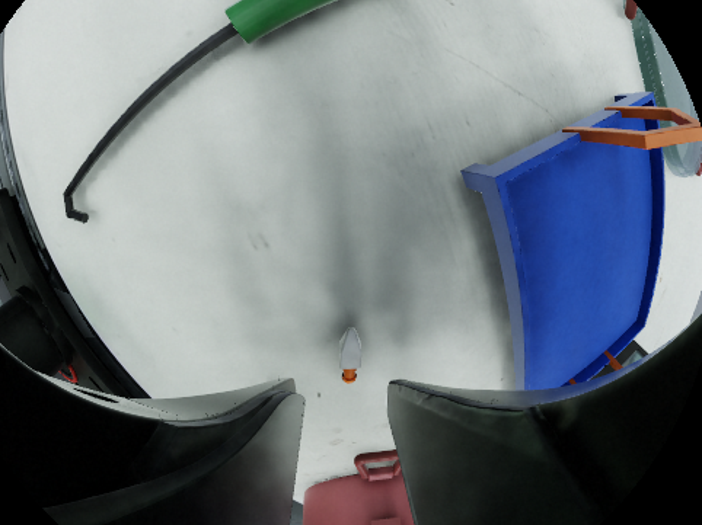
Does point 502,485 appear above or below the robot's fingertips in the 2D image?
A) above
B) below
B
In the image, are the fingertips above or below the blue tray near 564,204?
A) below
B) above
A
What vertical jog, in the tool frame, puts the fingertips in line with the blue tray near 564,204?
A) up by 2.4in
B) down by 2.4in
A
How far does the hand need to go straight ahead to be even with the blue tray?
0.3in
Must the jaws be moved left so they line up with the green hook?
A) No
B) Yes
B
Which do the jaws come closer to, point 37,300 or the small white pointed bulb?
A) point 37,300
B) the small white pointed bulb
B
